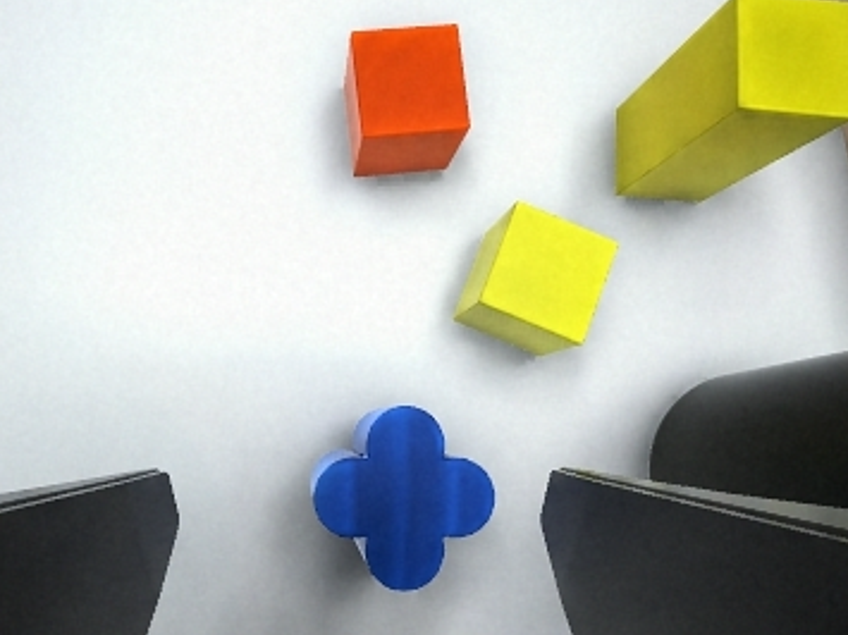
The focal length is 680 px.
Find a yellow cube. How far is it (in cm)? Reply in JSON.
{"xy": [533, 259], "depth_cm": 17.7}
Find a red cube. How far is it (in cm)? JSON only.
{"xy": [392, 132], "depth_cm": 17.7}
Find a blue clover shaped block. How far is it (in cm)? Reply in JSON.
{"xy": [409, 476], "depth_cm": 15.8}
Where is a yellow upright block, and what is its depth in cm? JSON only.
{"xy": [739, 70], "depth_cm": 15.4}
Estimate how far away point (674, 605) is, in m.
0.063
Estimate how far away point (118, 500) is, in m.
0.080
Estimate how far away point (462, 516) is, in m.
0.159
